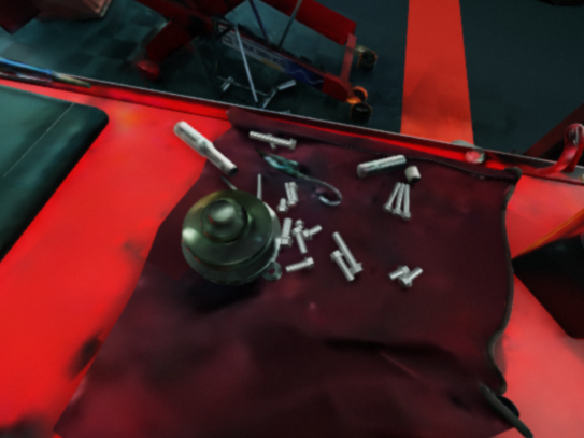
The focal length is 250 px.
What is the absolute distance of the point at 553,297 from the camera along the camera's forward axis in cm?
19.1

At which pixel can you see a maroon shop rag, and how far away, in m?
(398, 375), 0.163 m

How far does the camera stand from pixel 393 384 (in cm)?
15.5

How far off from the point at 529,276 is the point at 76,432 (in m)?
0.333

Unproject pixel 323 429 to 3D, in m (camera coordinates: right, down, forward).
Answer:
(0.019, 0.126, 0.148)

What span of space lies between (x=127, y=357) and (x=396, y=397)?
17.8cm

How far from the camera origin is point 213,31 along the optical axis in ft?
3.678

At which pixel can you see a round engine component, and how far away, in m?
[227,224], 0.150 m

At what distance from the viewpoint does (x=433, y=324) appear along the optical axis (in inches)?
7.60

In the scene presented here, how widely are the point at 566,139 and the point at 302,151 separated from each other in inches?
9.38

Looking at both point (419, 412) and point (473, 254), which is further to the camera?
point (473, 254)

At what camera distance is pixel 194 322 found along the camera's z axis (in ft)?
0.618

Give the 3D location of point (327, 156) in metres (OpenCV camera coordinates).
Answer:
(0.037, -0.066, 0.269)

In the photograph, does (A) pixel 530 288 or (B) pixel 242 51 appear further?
(B) pixel 242 51

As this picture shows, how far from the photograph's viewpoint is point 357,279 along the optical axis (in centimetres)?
21.1

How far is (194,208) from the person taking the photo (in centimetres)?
17.0

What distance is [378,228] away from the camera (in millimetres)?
233

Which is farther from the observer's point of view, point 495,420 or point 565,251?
point 565,251

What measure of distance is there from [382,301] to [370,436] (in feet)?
0.289
